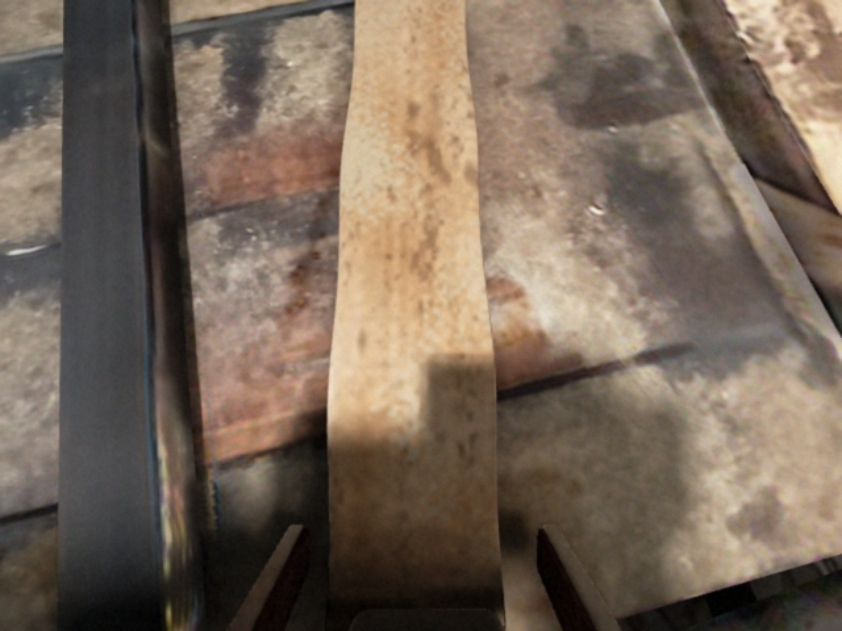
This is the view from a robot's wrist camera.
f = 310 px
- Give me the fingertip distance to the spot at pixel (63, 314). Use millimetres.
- About 173 millimeters
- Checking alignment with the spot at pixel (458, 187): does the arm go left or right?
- Right
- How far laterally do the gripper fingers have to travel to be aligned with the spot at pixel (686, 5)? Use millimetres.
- Right by 150 millimeters
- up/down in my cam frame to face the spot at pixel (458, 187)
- Up
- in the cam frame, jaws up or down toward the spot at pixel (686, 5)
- Up
